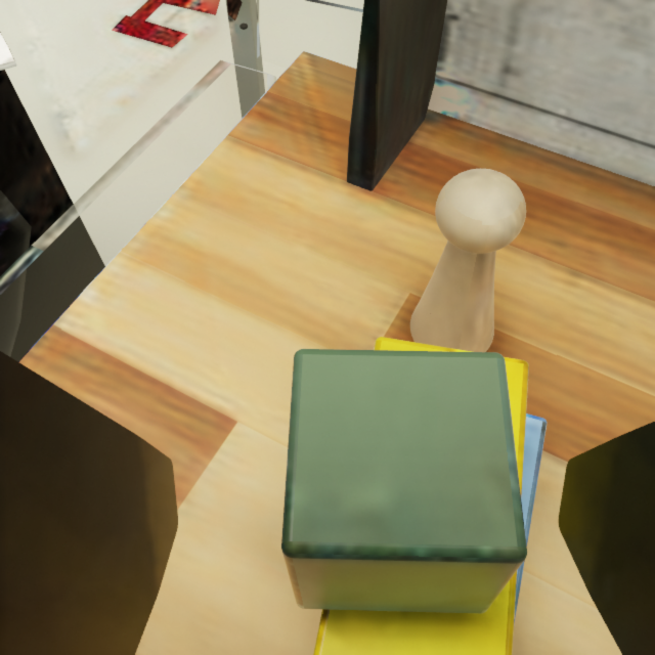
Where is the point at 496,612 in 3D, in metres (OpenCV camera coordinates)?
(0.026, 0.043, 0.107)

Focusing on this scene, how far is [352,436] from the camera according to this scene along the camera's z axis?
0.298 ft

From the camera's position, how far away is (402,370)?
0.315ft

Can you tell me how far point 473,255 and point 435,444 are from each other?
0.286 ft

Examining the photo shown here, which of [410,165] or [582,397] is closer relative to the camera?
[582,397]

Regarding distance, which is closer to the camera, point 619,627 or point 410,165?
point 619,627

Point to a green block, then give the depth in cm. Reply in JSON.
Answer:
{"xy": [415, 473], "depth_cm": 8.8}

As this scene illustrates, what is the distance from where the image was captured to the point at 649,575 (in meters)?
0.08

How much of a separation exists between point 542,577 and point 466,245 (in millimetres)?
81

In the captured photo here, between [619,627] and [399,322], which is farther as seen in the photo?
[399,322]

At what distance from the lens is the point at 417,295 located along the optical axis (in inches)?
8.37

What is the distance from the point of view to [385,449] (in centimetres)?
9.0

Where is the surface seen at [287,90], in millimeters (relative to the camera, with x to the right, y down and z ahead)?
(-15, -89, 265)

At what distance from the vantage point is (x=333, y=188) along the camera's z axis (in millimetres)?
237

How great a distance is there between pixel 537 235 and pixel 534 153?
3.8 cm

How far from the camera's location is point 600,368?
0.649 ft

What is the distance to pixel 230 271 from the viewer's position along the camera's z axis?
21.8 cm

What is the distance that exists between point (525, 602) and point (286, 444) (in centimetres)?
6.9
